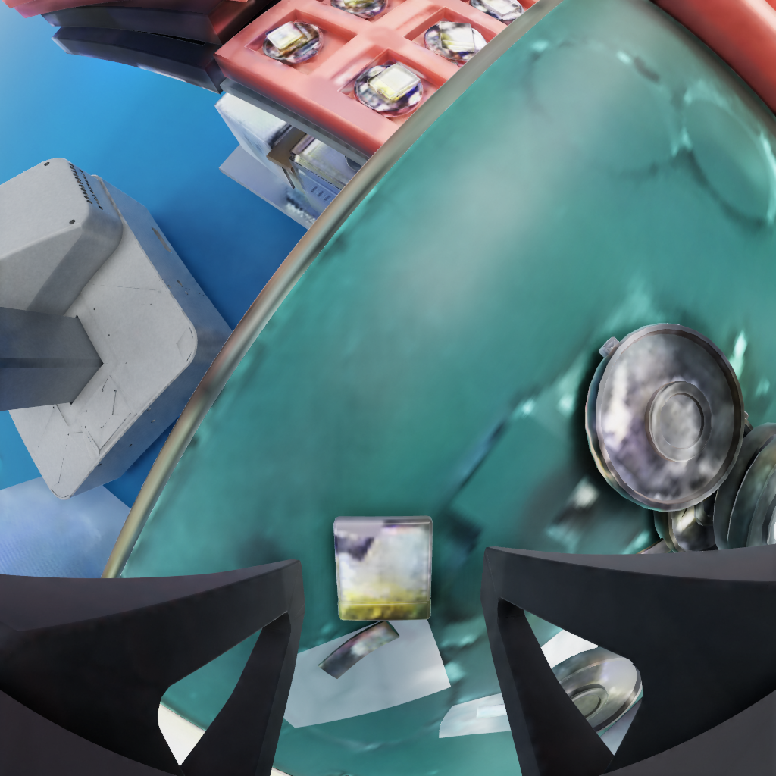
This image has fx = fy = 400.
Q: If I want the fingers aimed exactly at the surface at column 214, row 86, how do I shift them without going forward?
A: Roughly 14.0 cm to the left and 28.0 cm up.
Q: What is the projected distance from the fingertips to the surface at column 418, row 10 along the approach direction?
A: Looks like 12.6 cm.
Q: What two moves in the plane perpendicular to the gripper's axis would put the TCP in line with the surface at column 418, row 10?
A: To line the gripper up with the surface at column 418, row 10 in its own frame, it should move 2.1 cm to the right and 31.6 cm up.
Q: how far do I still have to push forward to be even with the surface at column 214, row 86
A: The surface at column 214, row 86: 16.0 cm.
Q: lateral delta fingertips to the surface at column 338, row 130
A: Around 3.3 cm to the left.
